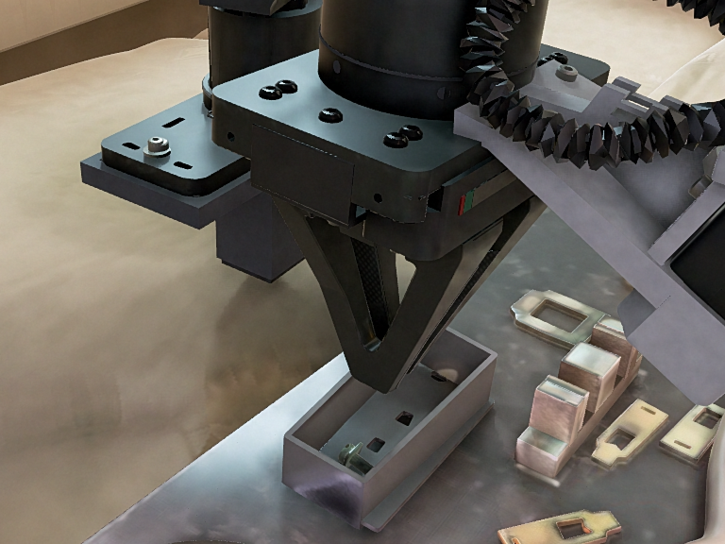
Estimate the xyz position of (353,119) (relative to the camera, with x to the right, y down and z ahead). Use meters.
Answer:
(-0.002, -0.037, 0.245)

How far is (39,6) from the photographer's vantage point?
971 millimetres

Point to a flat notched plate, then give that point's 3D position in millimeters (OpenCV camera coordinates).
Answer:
(647,422), at (102, 54, 372)

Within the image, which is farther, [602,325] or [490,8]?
[602,325]

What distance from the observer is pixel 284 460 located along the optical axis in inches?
12.96

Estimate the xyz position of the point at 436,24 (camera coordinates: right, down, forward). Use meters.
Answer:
(0.017, -0.057, 0.236)

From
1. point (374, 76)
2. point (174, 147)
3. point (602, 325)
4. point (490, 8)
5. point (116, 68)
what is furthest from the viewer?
point (116, 68)

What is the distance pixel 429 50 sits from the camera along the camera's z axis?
0.786ft

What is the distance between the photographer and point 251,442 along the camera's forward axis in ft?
1.164

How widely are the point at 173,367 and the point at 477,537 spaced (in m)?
0.307

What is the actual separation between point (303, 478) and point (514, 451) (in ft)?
0.257

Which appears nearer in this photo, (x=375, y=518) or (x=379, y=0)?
(x=379, y=0)

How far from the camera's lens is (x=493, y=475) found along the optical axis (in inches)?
13.71

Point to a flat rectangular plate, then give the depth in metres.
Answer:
(693,447), 0.362 metres

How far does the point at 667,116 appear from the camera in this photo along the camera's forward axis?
0.700 ft

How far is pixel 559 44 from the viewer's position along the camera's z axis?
103.7cm

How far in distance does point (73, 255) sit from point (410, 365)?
1.296 ft

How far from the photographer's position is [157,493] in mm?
332

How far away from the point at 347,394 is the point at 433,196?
0.134 metres
